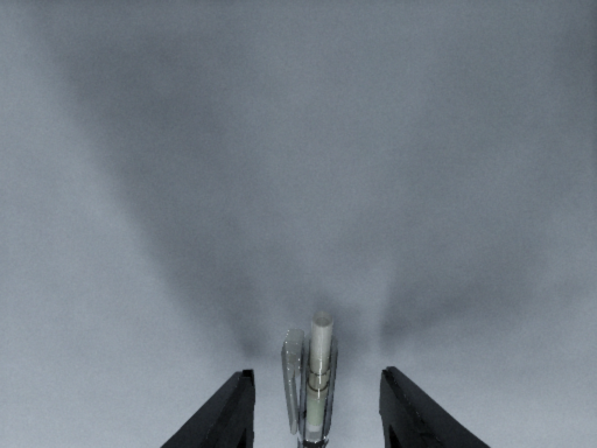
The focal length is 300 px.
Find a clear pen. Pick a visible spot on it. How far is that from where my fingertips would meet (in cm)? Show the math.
Where the fingertips would meet: pixel (315, 387), depth ≈ 8.7 cm
Clear pen: pixel (320, 385), depth ≈ 8.5 cm
Forward = object depth − fingertip depth = 8.5 − 8.7 = -0.2 cm
Right of the fingertips ≈ 0.1 cm
Down from the fingertips ≈ -0.2 cm
Straight-line distance = √(forward² + right² + down²) = √((-0.2)² + 0.1² + (-0.2)²) = 0.3 cm
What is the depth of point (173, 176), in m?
0.061
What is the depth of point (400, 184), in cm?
6.3
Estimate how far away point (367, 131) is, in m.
0.056
